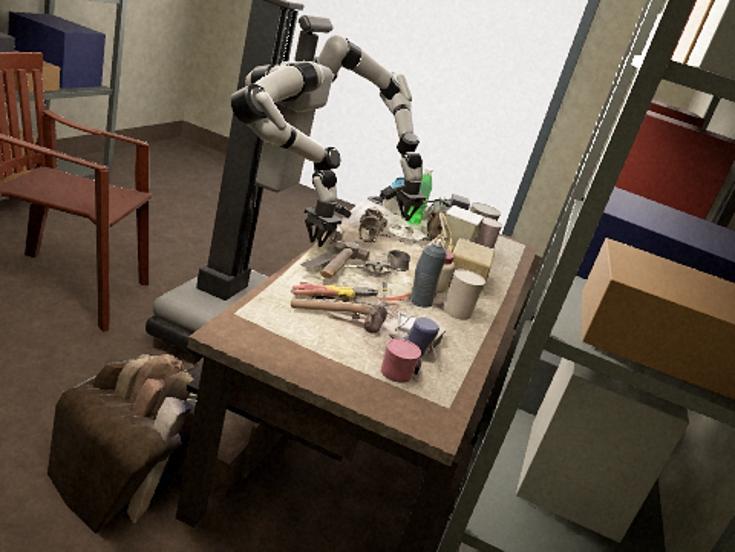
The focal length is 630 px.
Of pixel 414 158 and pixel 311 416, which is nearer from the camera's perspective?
pixel 311 416

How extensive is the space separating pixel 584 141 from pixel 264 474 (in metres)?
2.673

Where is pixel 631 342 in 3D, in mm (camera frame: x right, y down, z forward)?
(402, 101, 925)

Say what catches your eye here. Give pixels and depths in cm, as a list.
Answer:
- pink-red tub (400, 350): 143.9 cm
- brown cloth (129, 439): 153.1 cm
- hammer (342, 258): 189.4 cm
- beige tub (461, 308): 179.2 cm
- spray can (421, 281): 178.0 cm
- reddish-brown armchair (97, 204): 210.6 cm

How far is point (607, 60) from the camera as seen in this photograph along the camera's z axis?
3374 millimetres

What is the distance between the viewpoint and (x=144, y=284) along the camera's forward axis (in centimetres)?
262.3

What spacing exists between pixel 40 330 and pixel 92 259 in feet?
1.844

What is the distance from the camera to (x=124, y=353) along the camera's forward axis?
2.204m

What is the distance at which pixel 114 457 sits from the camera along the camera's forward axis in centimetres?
151.0

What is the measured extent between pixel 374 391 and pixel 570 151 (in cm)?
268.6

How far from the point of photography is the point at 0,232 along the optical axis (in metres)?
2.724

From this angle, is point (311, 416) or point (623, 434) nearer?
point (623, 434)

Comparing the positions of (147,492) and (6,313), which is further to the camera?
(6,313)

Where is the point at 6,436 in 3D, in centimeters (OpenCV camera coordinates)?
(-96.8, 43.1, 176.7)

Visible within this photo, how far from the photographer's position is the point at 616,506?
1.156 meters

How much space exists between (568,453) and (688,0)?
0.792 meters

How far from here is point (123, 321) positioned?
7.775ft

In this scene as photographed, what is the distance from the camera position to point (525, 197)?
3746 mm
